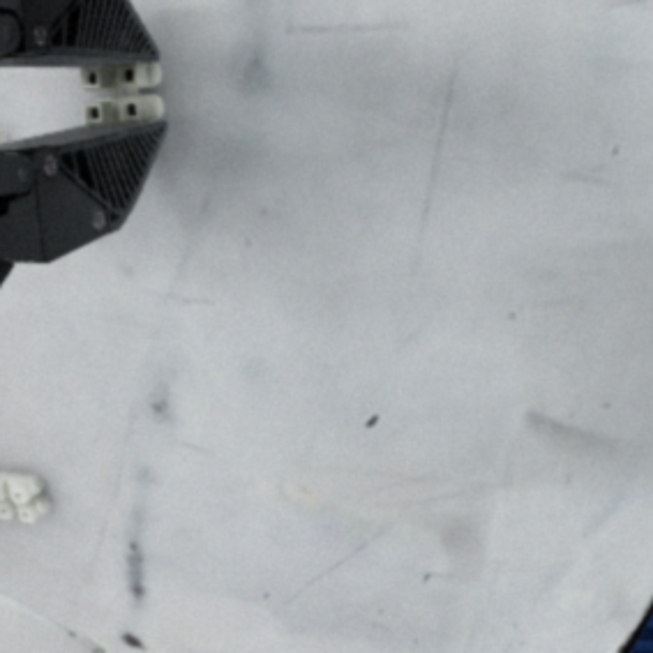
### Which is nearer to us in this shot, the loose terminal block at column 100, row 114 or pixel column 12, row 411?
The loose terminal block at column 100, row 114

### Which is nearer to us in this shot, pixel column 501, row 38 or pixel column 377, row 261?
Pixel column 501, row 38

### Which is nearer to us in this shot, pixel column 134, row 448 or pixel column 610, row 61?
Pixel column 610, row 61

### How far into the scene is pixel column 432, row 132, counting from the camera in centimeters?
About 19.5 centimetres

